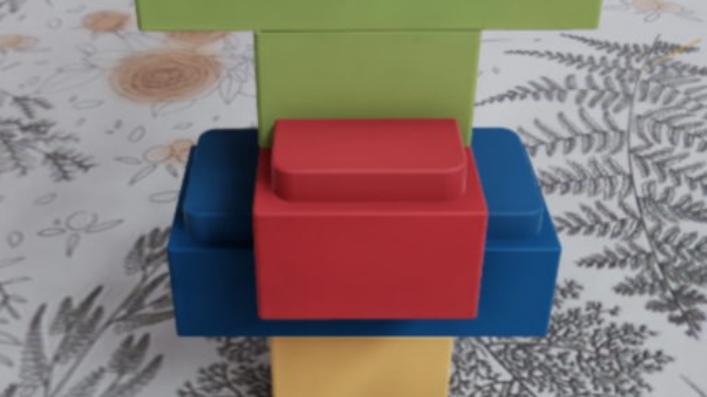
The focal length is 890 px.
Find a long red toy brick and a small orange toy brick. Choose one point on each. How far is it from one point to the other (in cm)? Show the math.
Long red toy brick: pixel (371, 232), depth: about 12.0 cm
Small orange toy brick: pixel (357, 390), depth: about 15.9 cm
Difference across the image: about 3.3 cm
Depth difference = 15.9 - 12.0 = 3.9 cm
Straight-line distance = sqrt(difference across the image^2 + depth difference^2) = sqrt(3.3^2 + 3.9^2) = 5.1 cm
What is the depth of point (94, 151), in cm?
27.4
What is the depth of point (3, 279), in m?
0.224
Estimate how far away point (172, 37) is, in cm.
34.4
